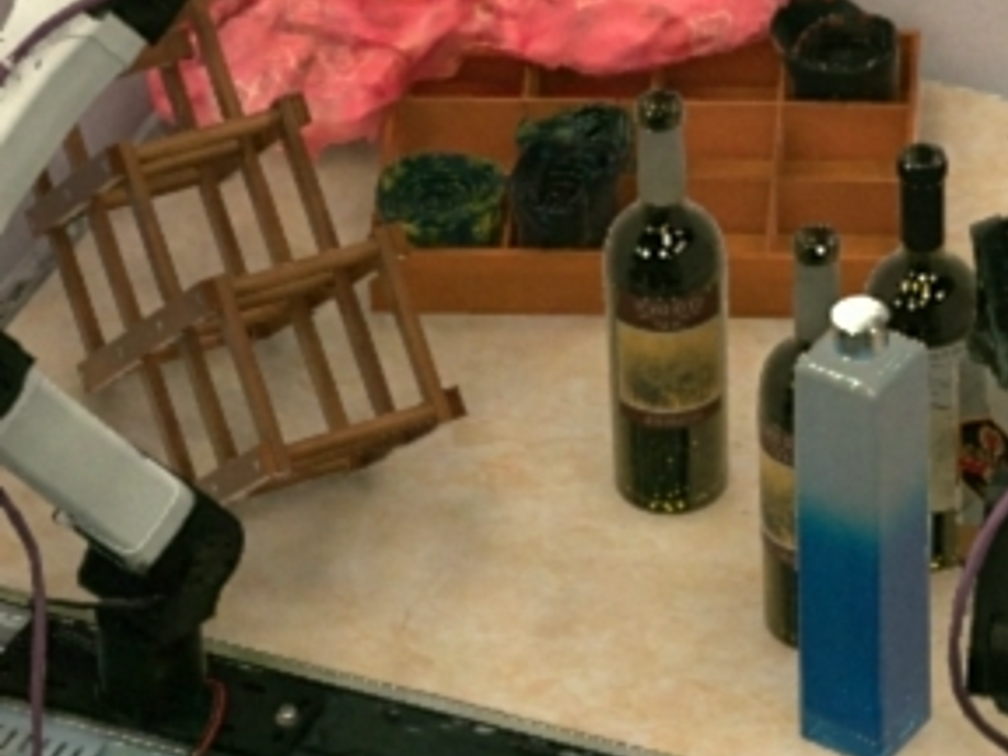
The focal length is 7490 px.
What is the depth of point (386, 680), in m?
4.523
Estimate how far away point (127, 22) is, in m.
4.184
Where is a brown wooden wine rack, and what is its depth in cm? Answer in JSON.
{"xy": [194, 320], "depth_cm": 447.1}
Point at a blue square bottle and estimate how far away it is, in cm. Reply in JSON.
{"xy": [852, 411], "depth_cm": 430.5}
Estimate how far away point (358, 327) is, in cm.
457.3
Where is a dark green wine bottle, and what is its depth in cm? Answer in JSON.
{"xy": [663, 449], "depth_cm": 461.4}
